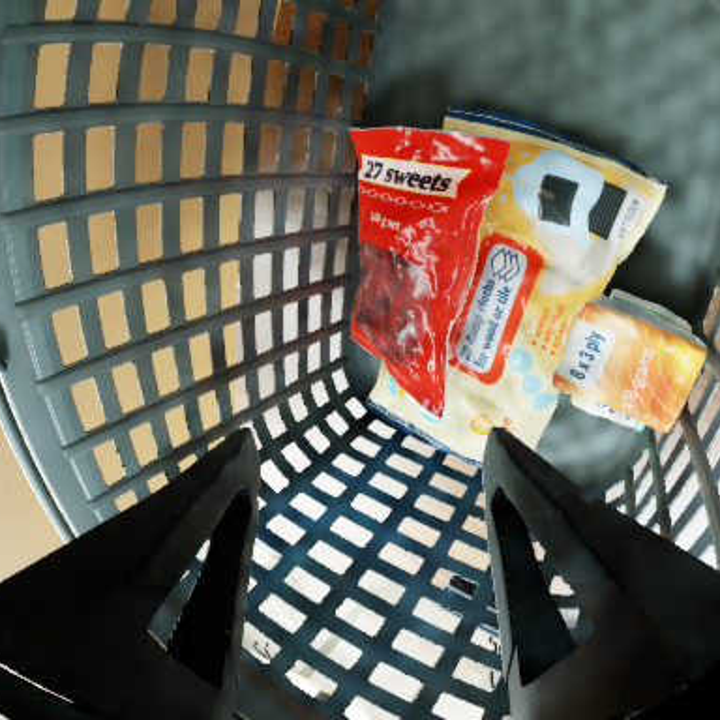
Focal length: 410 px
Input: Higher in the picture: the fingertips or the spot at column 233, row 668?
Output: the fingertips
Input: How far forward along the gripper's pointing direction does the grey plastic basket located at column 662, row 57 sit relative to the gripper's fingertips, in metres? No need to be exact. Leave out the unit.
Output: 0.13
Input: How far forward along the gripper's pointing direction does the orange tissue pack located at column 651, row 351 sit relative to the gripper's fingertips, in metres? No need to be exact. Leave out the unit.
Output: 0.07
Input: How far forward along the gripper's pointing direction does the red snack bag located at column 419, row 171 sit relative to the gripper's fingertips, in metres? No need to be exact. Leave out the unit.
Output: 0.15
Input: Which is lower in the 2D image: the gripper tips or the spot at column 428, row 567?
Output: the spot at column 428, row 567
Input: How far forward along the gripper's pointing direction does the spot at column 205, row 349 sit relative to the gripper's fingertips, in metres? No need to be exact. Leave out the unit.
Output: 0.29
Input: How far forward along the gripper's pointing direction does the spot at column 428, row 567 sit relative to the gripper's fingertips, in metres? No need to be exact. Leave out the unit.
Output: 0.04
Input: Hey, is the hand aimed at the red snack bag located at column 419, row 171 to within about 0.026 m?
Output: no
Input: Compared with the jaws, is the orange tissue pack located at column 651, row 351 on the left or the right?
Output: right
